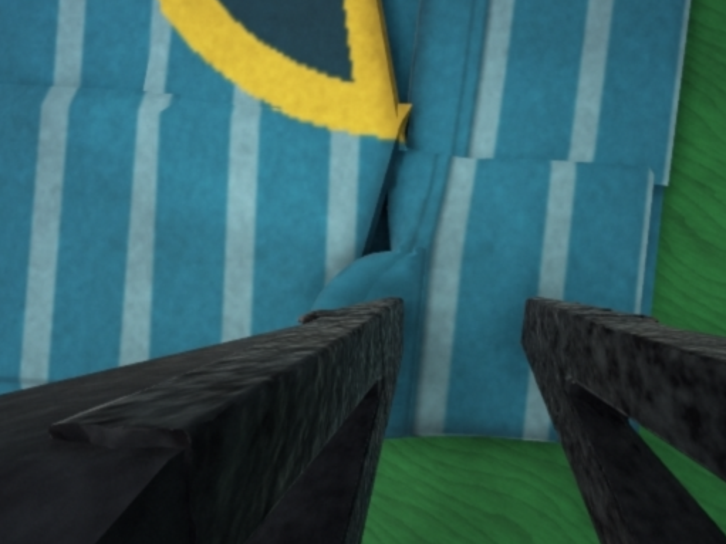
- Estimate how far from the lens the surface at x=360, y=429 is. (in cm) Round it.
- 7 cm.
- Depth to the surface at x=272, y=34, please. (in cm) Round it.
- 11 cm.
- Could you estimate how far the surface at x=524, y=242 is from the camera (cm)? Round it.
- 9 cm.
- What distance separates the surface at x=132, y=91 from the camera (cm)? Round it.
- 12 cm.
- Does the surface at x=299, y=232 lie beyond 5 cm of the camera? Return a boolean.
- True
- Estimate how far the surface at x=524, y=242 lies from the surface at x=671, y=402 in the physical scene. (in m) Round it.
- 0.06 m.
